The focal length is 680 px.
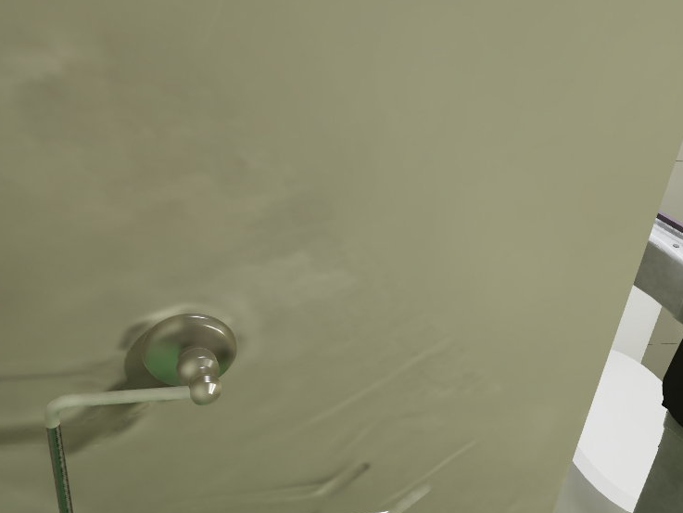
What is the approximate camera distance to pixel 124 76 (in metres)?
0.31

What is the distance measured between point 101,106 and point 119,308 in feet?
0.36

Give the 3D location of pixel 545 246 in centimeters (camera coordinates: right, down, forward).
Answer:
(12.0, -0.6, 38.9)

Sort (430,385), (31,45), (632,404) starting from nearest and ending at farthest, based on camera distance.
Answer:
(31,45) → (430,385) → (632,404)

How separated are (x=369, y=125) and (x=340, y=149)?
0.02 meters

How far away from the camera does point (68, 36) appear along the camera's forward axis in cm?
30.3

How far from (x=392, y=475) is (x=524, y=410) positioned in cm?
10.2

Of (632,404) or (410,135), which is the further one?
(632,404)

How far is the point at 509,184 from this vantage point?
0.36 meters

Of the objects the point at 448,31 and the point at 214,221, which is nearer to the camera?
the point at 448,31

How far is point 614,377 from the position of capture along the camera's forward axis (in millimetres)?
1595

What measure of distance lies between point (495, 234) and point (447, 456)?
0.18m

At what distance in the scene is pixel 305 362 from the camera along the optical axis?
412 mm

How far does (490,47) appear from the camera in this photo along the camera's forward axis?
32.3 centimetres

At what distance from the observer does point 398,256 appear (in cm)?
38.0

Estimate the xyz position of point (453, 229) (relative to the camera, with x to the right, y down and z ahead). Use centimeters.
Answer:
(6.3, -1.5, 37.5)

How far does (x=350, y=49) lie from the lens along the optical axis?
31.7cm
